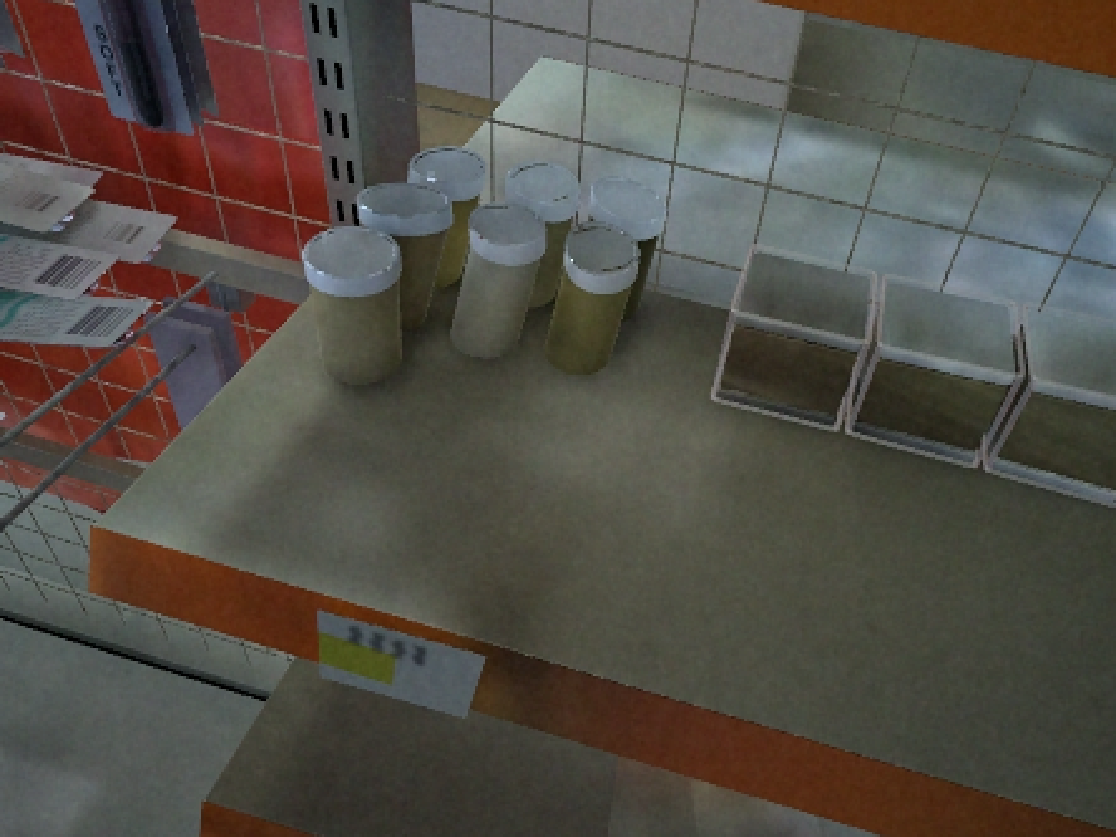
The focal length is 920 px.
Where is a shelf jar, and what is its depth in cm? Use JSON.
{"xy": [589, 317], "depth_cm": 53.7}
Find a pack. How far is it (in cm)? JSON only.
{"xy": [26, 312], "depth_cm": 55.0}
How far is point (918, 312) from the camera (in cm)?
54.2
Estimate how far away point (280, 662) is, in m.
1.277
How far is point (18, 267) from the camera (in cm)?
57.5
